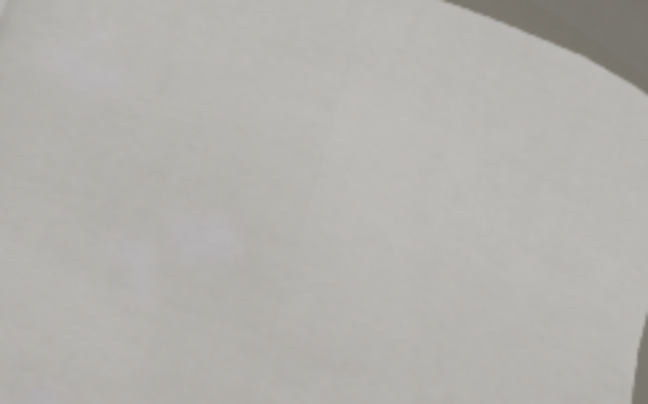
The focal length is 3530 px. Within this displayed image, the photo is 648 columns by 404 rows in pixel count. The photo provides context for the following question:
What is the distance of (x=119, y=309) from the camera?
0.397 m

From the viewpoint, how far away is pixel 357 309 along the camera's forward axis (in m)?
0.410

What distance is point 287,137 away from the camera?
0.427 metres

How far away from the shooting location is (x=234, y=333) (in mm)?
400

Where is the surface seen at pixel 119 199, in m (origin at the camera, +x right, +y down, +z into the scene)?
(-0.024, 0.000, 0.411)

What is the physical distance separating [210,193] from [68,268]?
0.96 inches

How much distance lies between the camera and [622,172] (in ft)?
1.465

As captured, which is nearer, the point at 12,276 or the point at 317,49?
the point at 12,276

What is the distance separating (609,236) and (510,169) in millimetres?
15

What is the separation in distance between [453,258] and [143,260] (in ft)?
0.134

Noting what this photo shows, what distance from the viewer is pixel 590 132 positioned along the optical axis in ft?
1.472

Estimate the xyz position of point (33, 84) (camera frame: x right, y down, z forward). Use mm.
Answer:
(-35, -14, 421)

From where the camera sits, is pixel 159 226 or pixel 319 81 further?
pixel 319 81

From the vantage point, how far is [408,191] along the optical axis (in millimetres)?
428

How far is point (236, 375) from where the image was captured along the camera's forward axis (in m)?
0.395

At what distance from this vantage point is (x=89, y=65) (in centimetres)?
42.6

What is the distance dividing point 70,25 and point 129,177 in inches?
1.01

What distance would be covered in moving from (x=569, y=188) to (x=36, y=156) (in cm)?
7.0

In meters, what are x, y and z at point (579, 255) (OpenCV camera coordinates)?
(0.031, 0.007, 0.433)

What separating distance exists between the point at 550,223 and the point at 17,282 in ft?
0.246
